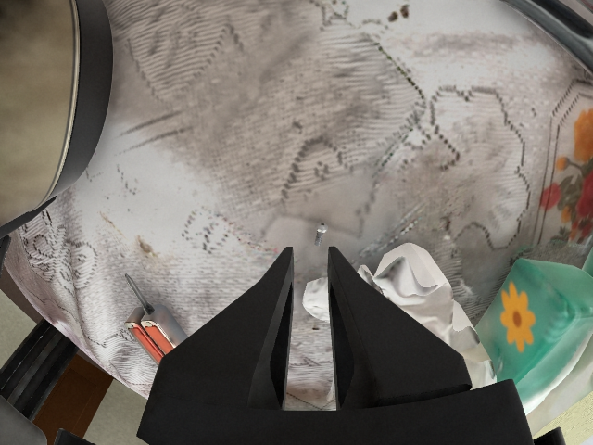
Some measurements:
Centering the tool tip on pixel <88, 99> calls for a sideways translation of 10 cm left.
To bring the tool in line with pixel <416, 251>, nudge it right.
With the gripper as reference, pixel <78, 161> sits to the left.
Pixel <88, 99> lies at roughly 9 cm from the camera.
